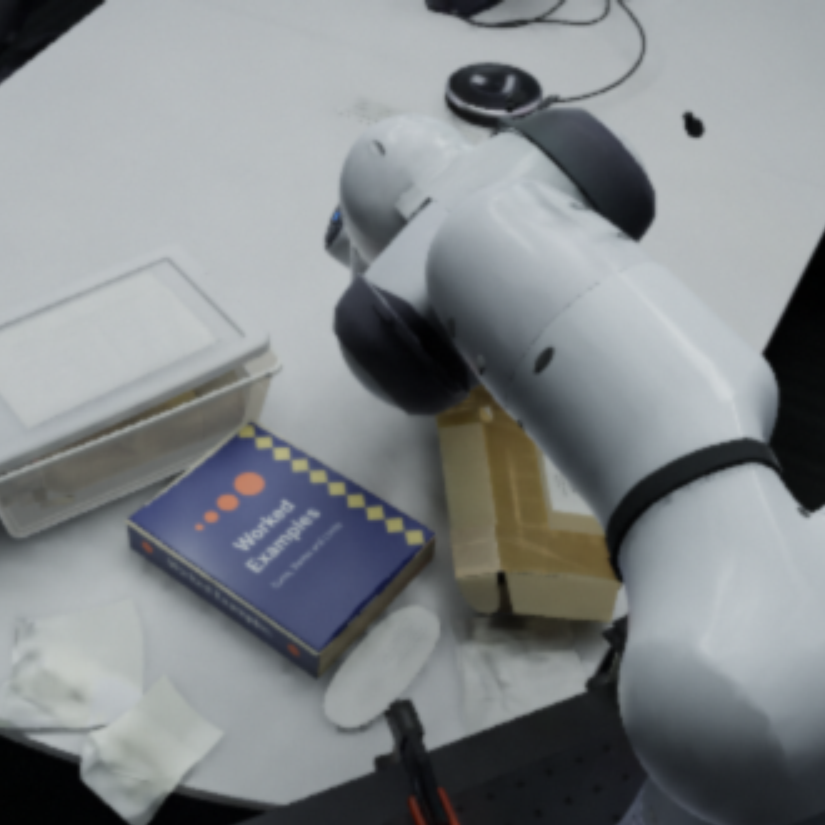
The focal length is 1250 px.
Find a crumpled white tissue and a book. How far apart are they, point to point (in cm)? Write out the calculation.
Crumpled white tissue: pixel (146, 746), depth ≈ 108.8 cm
Book: pixel (261, 563), depth ≈ 118.0 cm
Gap in the image plane ≈ 18.2 cm
Depth gap = 118.0 - 108.8 = 9.2 cm
Straight-line distance = sqrt(gap in the image plane^2 + depth gap^2) = sqrt(18.2^2 + 9.2^2) = 20.4 cm
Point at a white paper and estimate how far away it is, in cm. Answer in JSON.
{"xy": [98, 358], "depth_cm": 124.3}
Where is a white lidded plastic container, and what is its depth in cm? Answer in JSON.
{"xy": [136, 463], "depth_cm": 125.6}
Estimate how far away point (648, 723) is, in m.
0.520
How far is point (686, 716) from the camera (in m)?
0.502
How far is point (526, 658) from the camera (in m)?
1.164
